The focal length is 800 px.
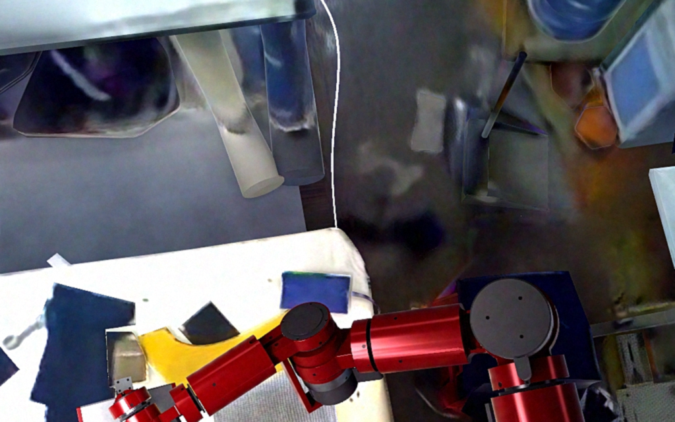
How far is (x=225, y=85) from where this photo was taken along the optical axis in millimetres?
1957

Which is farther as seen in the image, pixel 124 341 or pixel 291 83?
pixel 291 83

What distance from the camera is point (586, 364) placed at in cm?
190.1

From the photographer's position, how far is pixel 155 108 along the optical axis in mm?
1952

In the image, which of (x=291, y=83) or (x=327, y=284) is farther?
(x=291, y=83)

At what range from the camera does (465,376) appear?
2004 mm

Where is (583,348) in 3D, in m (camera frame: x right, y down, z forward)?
(0.590, 0.330, 1.911)

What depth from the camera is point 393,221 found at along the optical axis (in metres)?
2.42

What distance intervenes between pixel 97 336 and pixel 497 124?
4.894 feet

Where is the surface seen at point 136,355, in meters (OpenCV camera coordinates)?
(-0.357, 0.256, 1.409)

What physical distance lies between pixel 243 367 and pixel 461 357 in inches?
11.83

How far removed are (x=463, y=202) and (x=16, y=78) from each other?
4.323 feet

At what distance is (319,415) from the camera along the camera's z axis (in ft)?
4.66

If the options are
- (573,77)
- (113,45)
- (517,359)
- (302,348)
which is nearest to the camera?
(517,359)

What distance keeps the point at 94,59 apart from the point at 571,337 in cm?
131.7

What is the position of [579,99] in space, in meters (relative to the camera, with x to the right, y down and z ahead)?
(0.785, -0.362, 2.578)

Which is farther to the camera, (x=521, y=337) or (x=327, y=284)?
(x=327, y=284)

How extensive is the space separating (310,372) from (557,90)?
173.6 centimetres

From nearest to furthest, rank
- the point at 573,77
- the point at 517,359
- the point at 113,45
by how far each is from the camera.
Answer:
the point at 517,359 < the point at 113,45 < the point at 573,77

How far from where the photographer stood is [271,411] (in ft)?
4.65

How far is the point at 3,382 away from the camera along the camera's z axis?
1396 mm

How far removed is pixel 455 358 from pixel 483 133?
52.01 inches

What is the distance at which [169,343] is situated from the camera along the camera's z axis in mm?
1424
